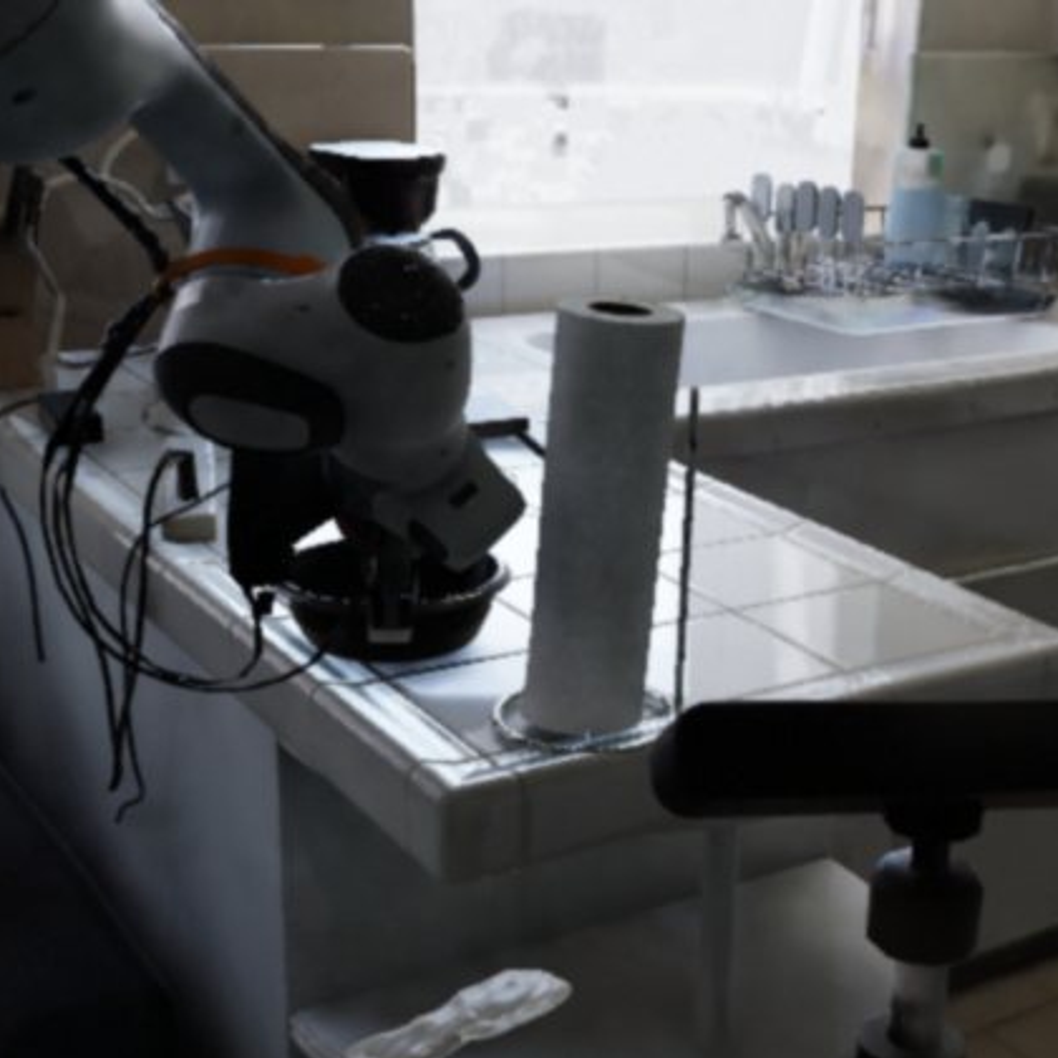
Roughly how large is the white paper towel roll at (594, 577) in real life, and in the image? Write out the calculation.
True size ≈ 29.1 cm
Endpoints: (579, 735), (622, 297)
Apparent size = sqrt((622 - 579)^2 + (735 - 297)^2) = 440 px
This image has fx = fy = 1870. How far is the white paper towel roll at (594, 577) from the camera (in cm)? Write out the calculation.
Distance = focal length * true size / apparent size = 1870 * 29.1 / 440 = 123.7 cm
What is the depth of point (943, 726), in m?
0.571
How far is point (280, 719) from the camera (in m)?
1.376
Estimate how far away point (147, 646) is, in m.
1.674
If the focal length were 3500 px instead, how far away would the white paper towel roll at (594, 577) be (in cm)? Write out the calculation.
Distance = focal length * true size / apparent size = 3500 * 29.1 / 440 = 231.5 cm
